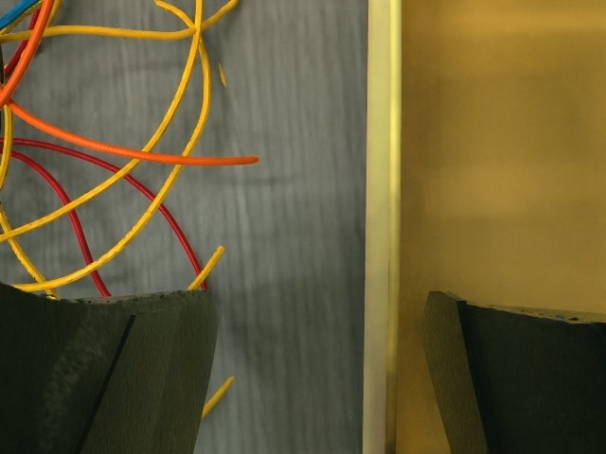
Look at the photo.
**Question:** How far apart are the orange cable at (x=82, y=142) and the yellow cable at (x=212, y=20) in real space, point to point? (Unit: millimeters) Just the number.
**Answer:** 52

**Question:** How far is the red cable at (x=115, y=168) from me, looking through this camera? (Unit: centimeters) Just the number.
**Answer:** 14

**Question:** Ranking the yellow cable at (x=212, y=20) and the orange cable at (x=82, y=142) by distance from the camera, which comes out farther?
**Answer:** yellow cable

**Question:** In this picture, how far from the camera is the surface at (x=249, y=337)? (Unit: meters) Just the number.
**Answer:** 0.14

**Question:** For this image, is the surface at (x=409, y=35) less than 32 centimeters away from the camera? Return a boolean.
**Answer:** true

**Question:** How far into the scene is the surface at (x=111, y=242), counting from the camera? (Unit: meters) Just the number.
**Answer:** 0.14

